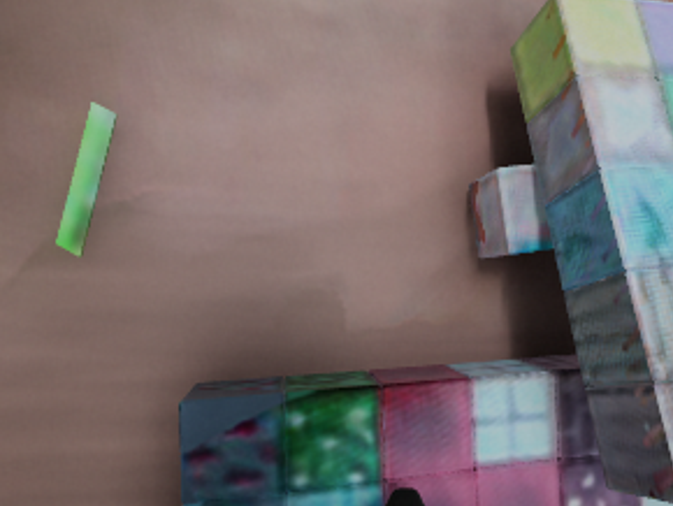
**Question:** How far does the surface at column 226, row 358 sit from the pale cube at column 495, row 203 (mm)? Number only.
**Answer:** 73

**Question:** Can you tell me whether the surface at column 483, row 328 or the surface at column 230, row 500 is closer to the camera?
**Answer:** surface at column 230, row 500

**Question:** What's the 3D distance the surface at column 613, row 282 to the surface at column 553, row 323 (mm)? Number only.
**Answer:** 47

**Question:** Depth ordering question: the surface at column 613, row 282 in front of the pale cube at column 495, row 203 relative to the camera? Write 1 for yes and 0 for no.
**Answer:** 1

**Question:** distance camera the surface at column 456, row 56
In mm, please. Number only.
**Answer:** 137

